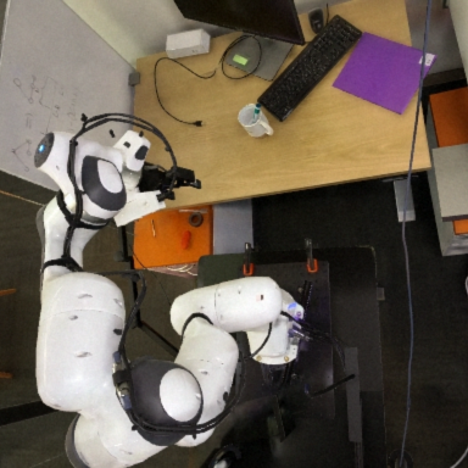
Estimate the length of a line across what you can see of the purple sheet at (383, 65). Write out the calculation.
Real span ~ 24.2 cm
Edge pixels: (369, 101), (394, 41)
Span in pixels = sqrt((394 - 369)**2 + (101 - 41)**2) = 65 px
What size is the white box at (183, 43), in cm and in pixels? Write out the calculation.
Real span ~ 18.8 cm
Edge pixels: (165, 46), (209, 39)
Span in pixels = sqrt((209 - 165)**2 + (46 - 39)**2) = 45 px
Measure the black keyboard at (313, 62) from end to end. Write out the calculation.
Real span ~ 45.4 cm
Edge pixels: (268, 111), (350, 23)
Span in pixels = sqrt((350 - 268)**2 + (111 - 23)**2) = 120 px
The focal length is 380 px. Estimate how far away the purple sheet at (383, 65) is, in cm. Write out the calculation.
Depth = focal length * real span / span in pixels = 380 * 24.2 / 65 = 141.5 cm
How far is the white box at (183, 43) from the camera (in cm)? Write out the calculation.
Depth = focal length * real span / span in pixels = 380 * 18.8 / 45 = 158.8 cm
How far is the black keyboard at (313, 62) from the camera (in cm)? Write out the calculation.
Depth = focal length * real span / span in pixels = 380 * 45.4 / 120 = 143.8 cm
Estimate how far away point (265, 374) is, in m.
1.127
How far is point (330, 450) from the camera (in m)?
1.069
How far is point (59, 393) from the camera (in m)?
0.462
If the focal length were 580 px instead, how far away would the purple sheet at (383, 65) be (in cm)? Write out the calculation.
Depth = focal length * real span / span in pixels = 580 * 24.2 / 65 = 215.9 cm
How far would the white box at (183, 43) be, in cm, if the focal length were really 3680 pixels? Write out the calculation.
Depth = focal length * real span / span in pixels = 3680 * 18.8 / 45 = 1537.4 cm
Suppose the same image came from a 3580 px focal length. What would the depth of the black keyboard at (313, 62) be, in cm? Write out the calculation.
Depth = focal length * real span / span in pixels = 3580 * 45.4 / 120 = 1354.4 cm
